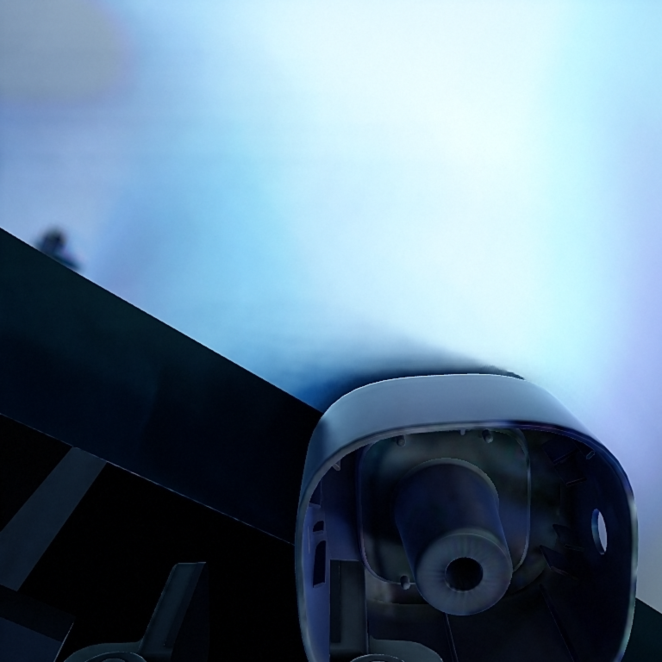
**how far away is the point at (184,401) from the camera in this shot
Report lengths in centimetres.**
About 21.4 centimetres

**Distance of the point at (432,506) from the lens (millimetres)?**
About 190 millimetres

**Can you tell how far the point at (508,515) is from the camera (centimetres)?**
About 21.3 centimetres

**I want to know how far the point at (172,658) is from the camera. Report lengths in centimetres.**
About 12.2 centimetres

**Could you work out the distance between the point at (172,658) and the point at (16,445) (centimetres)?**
About 30.0 centimetres

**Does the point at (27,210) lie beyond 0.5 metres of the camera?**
No

